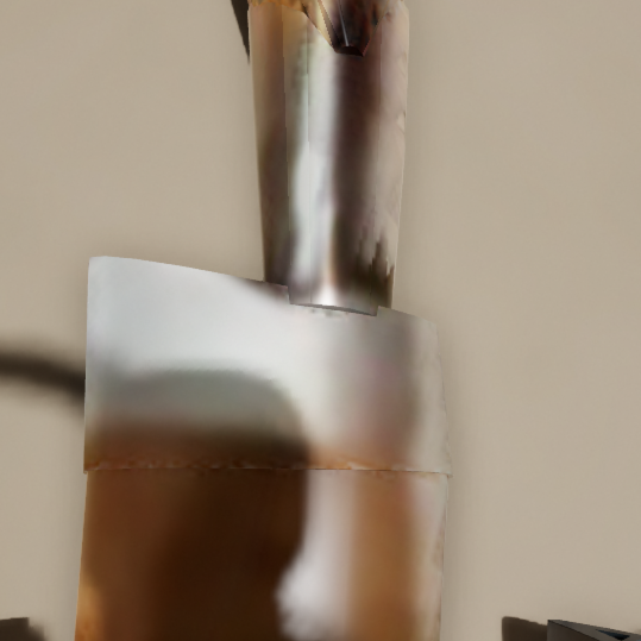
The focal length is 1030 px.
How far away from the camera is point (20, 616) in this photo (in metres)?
0.148

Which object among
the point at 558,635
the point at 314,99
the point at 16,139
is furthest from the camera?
the point at 16,139

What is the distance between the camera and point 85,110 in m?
0.171

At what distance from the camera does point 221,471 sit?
12.9 centimetres

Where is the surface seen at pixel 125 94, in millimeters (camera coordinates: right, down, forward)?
(-32, -37, 171)

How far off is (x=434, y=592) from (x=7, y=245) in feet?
0.283

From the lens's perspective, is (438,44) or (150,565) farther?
(438,44)

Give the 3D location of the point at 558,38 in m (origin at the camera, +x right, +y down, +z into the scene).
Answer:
(0.040, -0.047, 0.172)

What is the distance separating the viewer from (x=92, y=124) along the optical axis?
170mm

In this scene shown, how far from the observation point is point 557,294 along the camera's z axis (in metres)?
0.159

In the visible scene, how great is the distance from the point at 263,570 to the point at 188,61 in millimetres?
89

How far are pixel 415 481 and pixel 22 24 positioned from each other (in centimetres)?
10.4

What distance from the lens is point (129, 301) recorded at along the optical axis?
0.444ft

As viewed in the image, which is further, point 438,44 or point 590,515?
point 438,44

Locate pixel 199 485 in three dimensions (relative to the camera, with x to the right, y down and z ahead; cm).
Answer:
(-1.5, 2.1, 12.9)

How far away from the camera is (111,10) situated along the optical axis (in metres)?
0.176

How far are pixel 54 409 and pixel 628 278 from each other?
0.091 metres

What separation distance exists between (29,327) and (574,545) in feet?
0.291

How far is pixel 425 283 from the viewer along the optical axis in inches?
6.31

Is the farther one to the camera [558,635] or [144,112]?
[144,112]

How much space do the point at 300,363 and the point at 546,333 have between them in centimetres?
4.5

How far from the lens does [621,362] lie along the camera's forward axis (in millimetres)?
156

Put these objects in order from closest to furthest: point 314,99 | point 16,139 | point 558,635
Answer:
point 558,635 < point 314,99 < point 16,139
